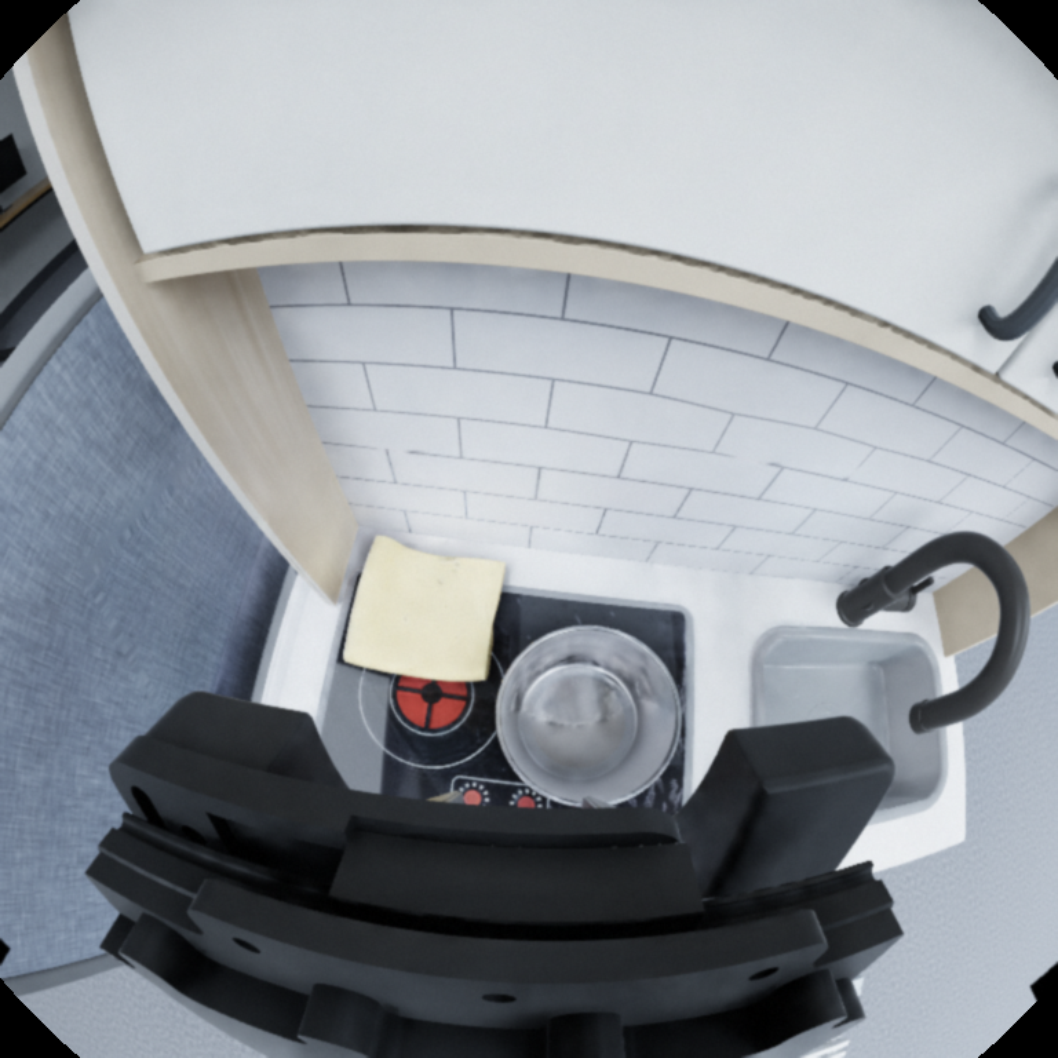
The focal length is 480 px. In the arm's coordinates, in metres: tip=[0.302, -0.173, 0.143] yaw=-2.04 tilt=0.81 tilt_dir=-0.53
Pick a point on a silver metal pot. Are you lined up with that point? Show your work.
Silver metal pot: at (584, 710)
Where the gripper would land, going straight down: (508, 787)
Gap right in the image ≈ 0.052 m
Gap up in the image ≈ 0.058 m
Image right, in the arm's axes = (cos(yaw), sin(yaw)) = (cos(-2.04), sin(-2.04)) = (-0.452, -0.892)
Image up, in the arm's axes = (-sin(yaw), cos(yaw)) = (0.892, -0.452)
Move = gap right * image right + gap up * image up = 0.052 * (-0.452, -0.892) + 0.058 * (0.892, -0.452) = (0.028, -0.073) m
Goal = tip + move = (0.302, -0.173) + (0.028, -0.073) = (0.330, -0.246) m
Distance to move = sqrt(0.028^2 + (-0.073)^2) = 0.078 m
Lined up (within 0.02 m)? 0.078 >= 0.02, so no
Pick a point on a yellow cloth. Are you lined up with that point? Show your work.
Yellow cloth: at (433, 610)
Where the gripper would land, going straight down: (508, 787)
Gap right in the image ≈ -0.062 m
Gap up in the image ≈ 0.124 m
Image right, in the arm's axes = (cos(yaw), sin(yaw)) = (cos(-2.04), sin(-2.04)) = (-0.452, -0.892)
Image up, in the arm's axes = (-sin(yaw), cos(yaw)) = (0.892, -0.452)
Move = gap right * image right + gap up * image up = -0.062 * (-0.452, -0.892) + 0.124 * (0.892, -0.452) = (0.139, -0.001) m
Goal = tip + move = (0.302, -0.173) + (0.139, -0.001) = (0.441, -0.174) m
Distance to move = sqrt(0.139^2 + (-0.001)^2) = 0.139 m
Lined up (within 0.02 m)? 0.139 >= 0.02, so no
